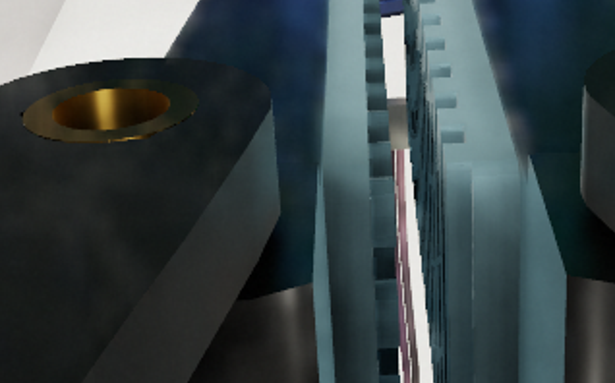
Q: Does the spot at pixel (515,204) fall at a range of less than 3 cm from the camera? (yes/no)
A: no
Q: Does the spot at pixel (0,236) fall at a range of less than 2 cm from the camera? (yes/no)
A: no
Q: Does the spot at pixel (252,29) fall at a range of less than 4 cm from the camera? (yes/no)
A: no
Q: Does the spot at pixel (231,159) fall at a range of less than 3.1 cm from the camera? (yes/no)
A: no
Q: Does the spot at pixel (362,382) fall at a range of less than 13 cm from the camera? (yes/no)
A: yes
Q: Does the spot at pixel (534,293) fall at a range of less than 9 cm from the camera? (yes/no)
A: yes
